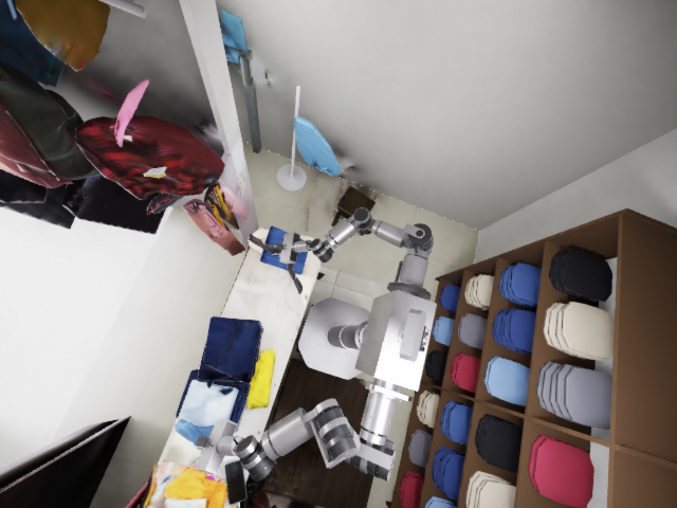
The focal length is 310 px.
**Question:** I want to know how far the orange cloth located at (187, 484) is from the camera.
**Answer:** Roughly 1.38 m from the viewpoint.

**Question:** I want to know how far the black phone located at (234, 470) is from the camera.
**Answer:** Roughly 1.43 m from the viewpoint.

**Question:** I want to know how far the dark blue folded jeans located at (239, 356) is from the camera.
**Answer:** Roughly 1.32 m from the viewpoint.

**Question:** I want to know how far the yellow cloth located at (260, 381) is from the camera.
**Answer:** Roughly 1.53 m from the viewpoint.

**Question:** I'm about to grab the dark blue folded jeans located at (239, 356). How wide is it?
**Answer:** Close to 0.21 m.

